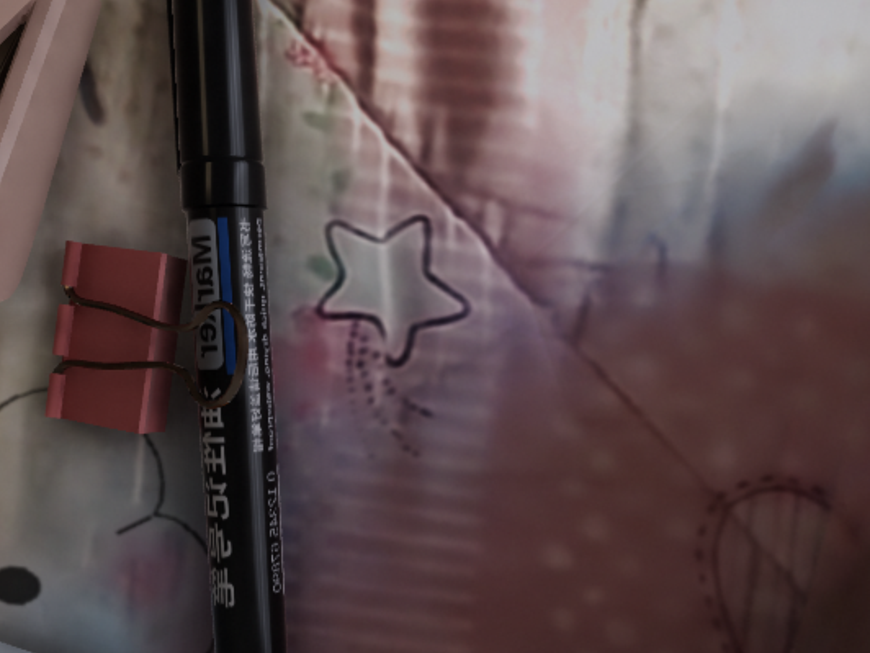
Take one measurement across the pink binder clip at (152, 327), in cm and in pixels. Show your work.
Actual size ≈ 3.2 cm
Edges: (140, 433), (162, 253)
Size in pixels = √((162 − 140)² + (433 − 253)²) = 181 px
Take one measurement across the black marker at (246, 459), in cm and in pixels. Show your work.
Actual size ≈ 1.4 cm
Edges: (201, 462), (277, 457)
Size in pixels = √((277 − 201)² + (462 − 457)²) = 76 px
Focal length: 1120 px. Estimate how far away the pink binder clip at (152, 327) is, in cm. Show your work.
Distance from the camera = focal length × actual size / size in pixels = 1120 × 3.2 / 181 = 19.8 cm
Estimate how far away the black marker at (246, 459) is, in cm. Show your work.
Distance from the camera = focal length × actual size / size in pixels = 1120 × 1.4 / 76 = 20.6 cm
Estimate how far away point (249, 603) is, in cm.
20.2
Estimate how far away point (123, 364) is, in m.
0.20
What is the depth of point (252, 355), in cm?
20.0
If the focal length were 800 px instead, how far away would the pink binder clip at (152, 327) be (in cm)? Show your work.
Distance from the camera = focal length × actual size / size in pixels = 800 × 3.2 / 181 = 14.1 cm
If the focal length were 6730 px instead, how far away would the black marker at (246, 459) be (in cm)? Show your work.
Distance from the camera = focal length × actual size / size in pixels = 6730 × 1.4 / 76 = 124.0 cm
